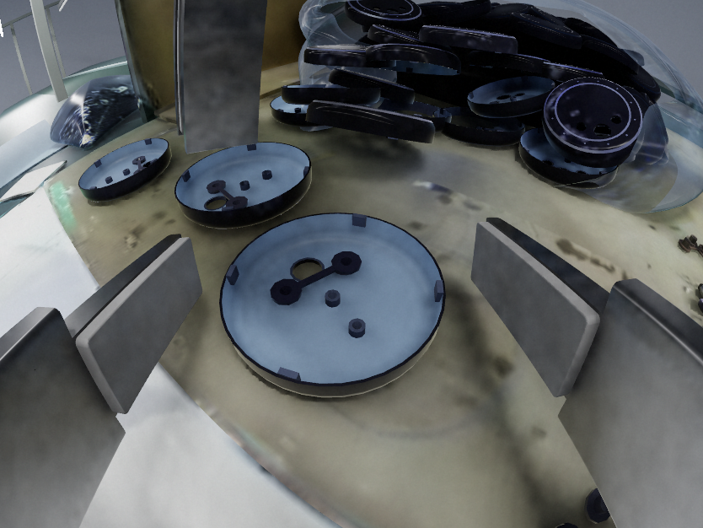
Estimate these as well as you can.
Prompt: Answer this for the image: the point at (412, 24) closer to the camera than the point at (249, 471)? Return a boolean.
Response: False

Prompt: Give me the direct distance from the point at (434, 187) to the point at (249, 471). Give it in millimeters.
Response: My estimate is 138 mm.

Prompt: What's farther from the viewpoint: the point at (248, 509) or the point at (374, 309)?
Response: Probably the point at (374, 309).

Prompt: Depth to the point at (434, 187), please. Give it in millimeters.
Response: Maybe 152 mm.

Prompt: What's the distance to the point at (94, 287) from the camera position, in millimeters?
Response: 116 mm.

